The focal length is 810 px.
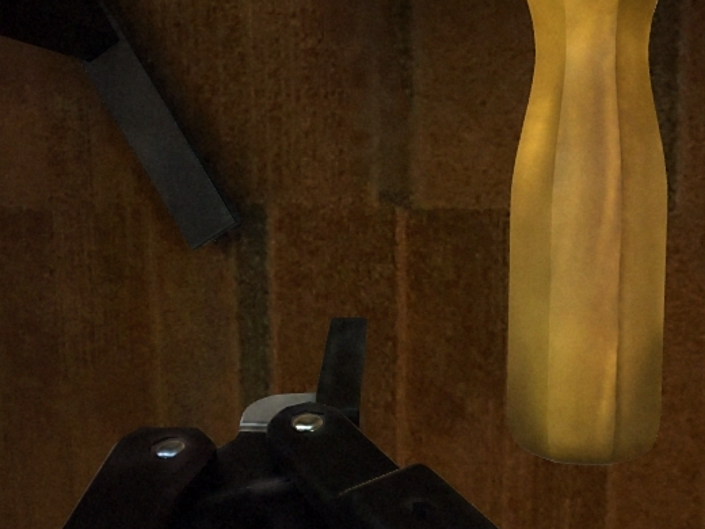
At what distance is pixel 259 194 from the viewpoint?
1059 mm

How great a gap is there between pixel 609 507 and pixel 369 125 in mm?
560

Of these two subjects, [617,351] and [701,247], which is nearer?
[617,351]

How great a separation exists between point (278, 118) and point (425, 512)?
98.2cm

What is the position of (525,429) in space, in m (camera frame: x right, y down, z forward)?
(0.039, 0.038, 0.182)

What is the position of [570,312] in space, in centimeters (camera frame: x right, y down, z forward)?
(4.7, 1.0, 17.1)

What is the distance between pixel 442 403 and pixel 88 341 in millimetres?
491

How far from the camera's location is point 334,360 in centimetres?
14.1

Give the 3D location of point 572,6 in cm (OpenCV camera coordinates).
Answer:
(4.6, -5.4, 17.1)

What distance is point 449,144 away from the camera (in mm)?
995

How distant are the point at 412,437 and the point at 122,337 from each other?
0.416 meters

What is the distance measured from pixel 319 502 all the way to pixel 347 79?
3.129 feet

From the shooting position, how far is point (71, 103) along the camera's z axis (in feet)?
3.652

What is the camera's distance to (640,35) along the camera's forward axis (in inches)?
6.81

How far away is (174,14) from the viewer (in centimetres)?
106.9

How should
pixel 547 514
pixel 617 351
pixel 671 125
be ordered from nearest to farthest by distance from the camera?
1. pixel 617 351
2. pixel 671 125
3. pixel 547 514

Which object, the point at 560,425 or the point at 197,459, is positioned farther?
the point at 560,425

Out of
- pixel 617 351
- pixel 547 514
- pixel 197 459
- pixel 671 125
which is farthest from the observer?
pixel 547 514

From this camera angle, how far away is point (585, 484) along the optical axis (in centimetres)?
98.3

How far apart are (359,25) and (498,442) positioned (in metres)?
0.545

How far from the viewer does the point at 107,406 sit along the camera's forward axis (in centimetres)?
113.3

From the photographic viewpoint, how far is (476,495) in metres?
1.017

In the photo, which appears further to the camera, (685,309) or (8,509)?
(8,509)
